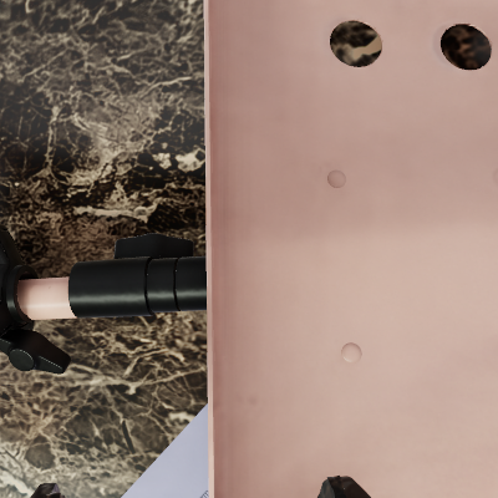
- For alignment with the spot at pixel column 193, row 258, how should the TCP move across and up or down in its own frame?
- 0.1 centimeters right, then 2.2 centimeters down
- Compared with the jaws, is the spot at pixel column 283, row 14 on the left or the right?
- Right
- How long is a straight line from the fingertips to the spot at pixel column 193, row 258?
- Roughly 12.4 centimeters
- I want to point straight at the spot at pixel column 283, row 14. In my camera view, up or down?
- Up
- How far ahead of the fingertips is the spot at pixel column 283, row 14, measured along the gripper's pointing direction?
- Roughly 15.9 centimeters
